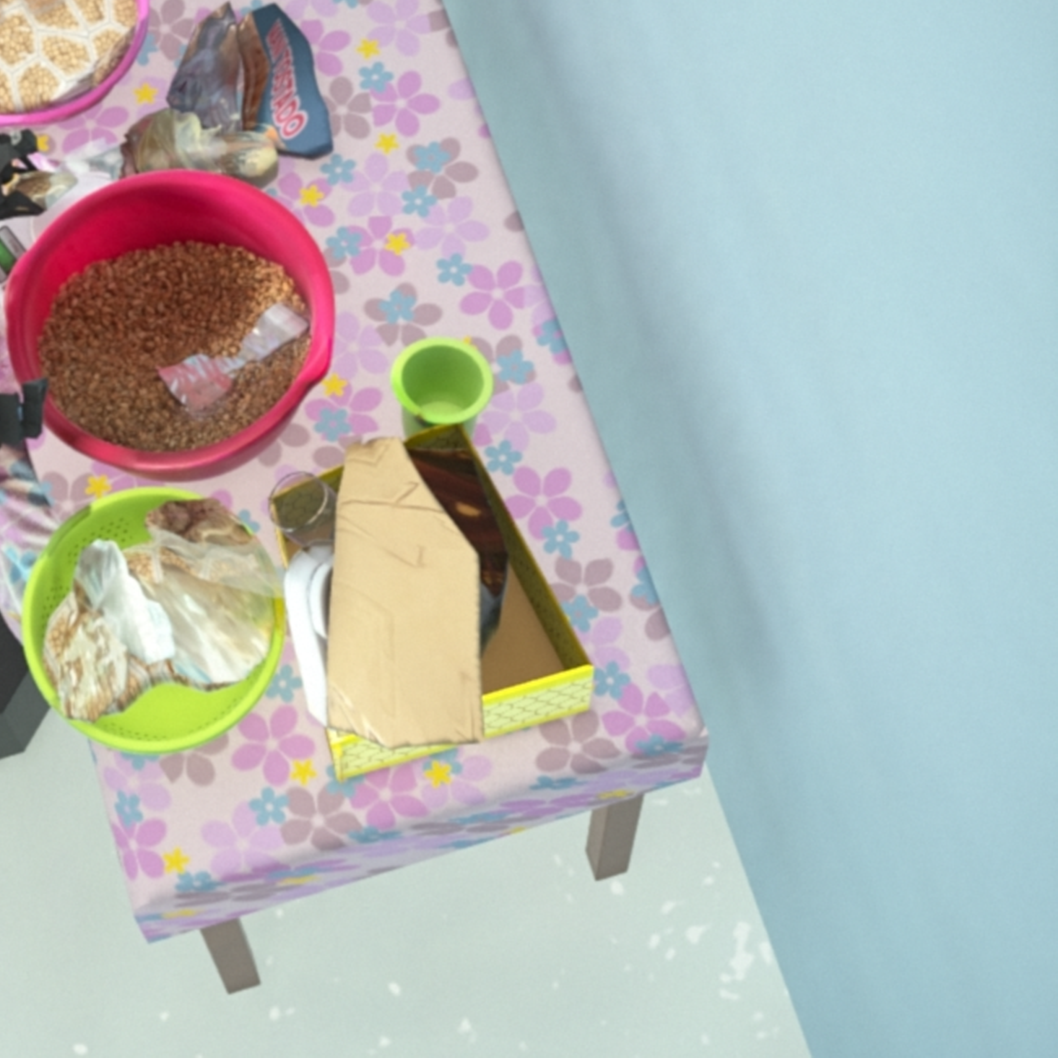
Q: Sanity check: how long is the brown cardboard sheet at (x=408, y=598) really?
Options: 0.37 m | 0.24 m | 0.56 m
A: 0.37 m
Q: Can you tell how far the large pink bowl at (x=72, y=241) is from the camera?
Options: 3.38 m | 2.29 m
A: 3.38 m
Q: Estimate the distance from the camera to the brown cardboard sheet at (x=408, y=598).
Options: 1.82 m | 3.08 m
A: 3.08 m
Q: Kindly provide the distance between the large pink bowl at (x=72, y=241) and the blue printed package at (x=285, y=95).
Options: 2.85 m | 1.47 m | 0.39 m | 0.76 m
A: 0.39 m
